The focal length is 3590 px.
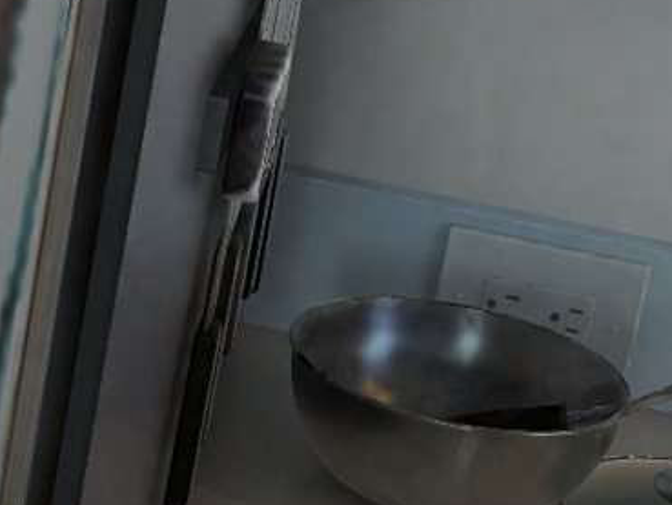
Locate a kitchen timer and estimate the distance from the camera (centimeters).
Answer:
(272,77), 168.5 centimeters

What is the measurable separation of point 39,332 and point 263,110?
0.34 meters

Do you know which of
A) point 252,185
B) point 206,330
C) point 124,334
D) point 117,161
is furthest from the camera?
point 206,330

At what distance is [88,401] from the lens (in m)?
1.44

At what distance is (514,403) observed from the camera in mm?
2078

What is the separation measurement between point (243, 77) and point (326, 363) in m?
0.40

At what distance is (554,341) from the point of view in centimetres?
206.8

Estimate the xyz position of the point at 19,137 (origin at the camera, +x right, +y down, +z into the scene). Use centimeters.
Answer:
(-11.5, -4.1, 129.7)

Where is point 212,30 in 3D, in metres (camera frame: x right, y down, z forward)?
(-0.056, -0.101, 1.633)

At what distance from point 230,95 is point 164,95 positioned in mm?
196

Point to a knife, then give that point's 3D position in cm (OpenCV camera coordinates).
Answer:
[175,487], at (-8.2, 12.0, 182.8)

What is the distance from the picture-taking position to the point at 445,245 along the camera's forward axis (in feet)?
7.12

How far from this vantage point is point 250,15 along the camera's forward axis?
1815mm

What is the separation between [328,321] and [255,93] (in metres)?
0.39

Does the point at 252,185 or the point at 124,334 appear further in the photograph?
the point at 252,185

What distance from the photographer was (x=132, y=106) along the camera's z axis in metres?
1.40

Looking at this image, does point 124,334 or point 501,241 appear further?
point 501,241

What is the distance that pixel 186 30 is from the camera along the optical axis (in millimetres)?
1522

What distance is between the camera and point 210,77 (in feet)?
5.49

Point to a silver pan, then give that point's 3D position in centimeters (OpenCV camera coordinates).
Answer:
(388, 407), at (2.8, 8.2, 190.9)
